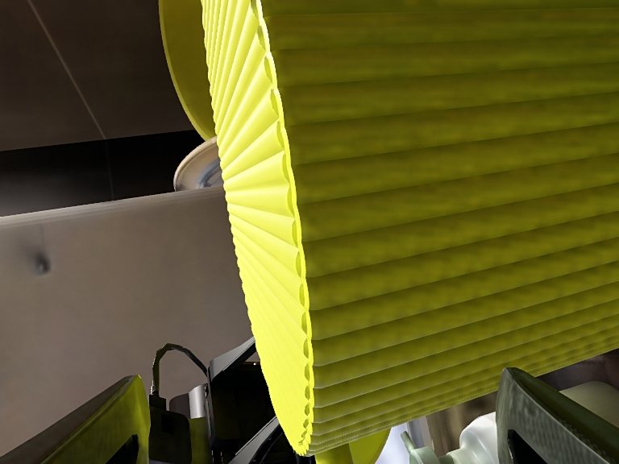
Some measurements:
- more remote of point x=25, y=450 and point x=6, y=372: point x=6, y=372
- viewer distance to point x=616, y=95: 136 millimeters
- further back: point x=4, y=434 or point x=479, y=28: point x=4, y=434
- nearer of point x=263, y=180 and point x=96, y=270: point x=263, y=180
